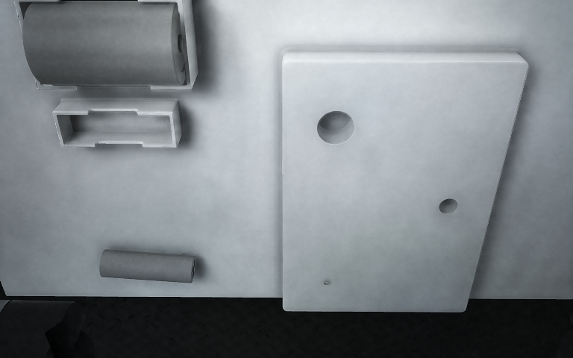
Estimate the distance between the camera and the spot at pixel (x=359, y=337). Measure in centimeters. No need to be exact.
35 cm.

i need the depth for the grey thin rod located at (x=150, y=265)
Measure in centimeters. No need to be exact.
29 cm.

how far behind the spot at pixel (x=54, y=303), depth-wise, is the spot at pixel (x=483, y=74)? Measure in centimeters. No need to be exact.
15 cm.

